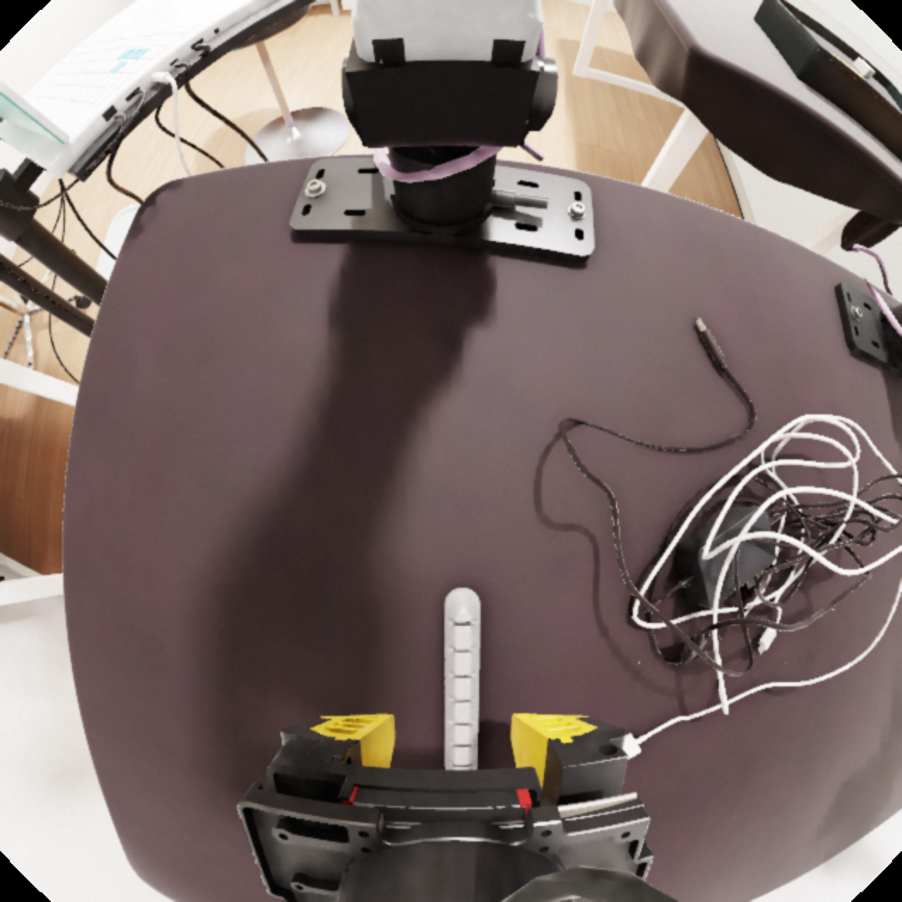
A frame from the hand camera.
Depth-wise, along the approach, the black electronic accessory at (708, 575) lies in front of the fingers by 3 cm.
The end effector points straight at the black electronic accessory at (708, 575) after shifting 14 cm right and 6 cm up.
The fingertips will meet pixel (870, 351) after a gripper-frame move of 38 cm right, 22 cm up and 5 cm forward.
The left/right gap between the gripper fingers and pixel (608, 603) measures 9 cm right.
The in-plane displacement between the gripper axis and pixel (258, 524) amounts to 11 cm left and 9 cm up.
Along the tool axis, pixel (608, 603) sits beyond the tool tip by 5 cm.
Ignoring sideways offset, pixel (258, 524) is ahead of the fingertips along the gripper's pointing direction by 5 cm.
